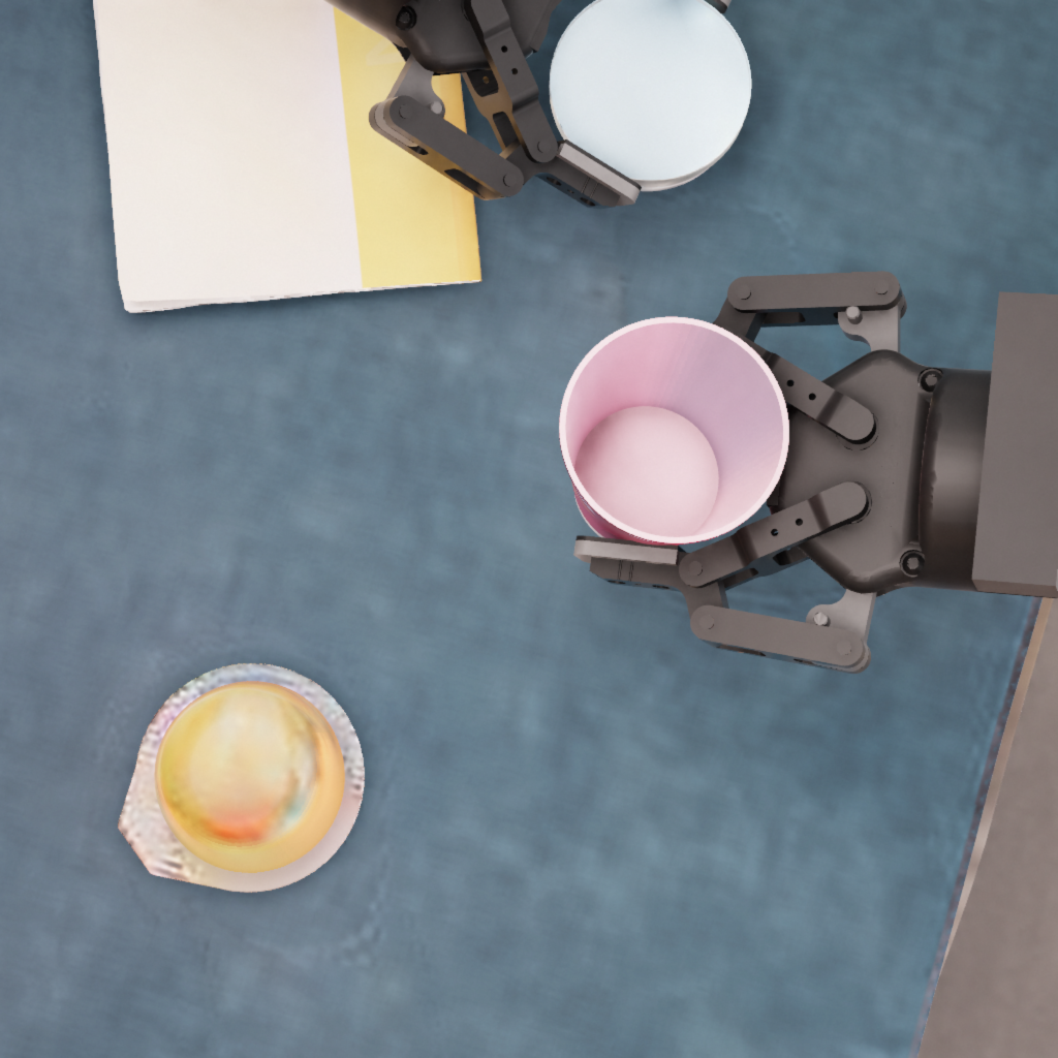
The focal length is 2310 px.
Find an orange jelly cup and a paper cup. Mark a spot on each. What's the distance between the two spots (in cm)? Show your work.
Orange jelly cup: pixel (271, 785), depth ≈ 86.7 cm
Paper cup: pixel (690, 455), depth ≈ 85.0 cm
Gap across the image ≈ 19.9 cm
Depth gap = 86.7 - 85.0 = 1.7 cm
Distance = √(gap across the image² + depth gap²) = √(19.9² + 1.7²) = 20.0 cm
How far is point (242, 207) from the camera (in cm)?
94.7
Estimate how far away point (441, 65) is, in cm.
85.5
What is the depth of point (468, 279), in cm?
95.2
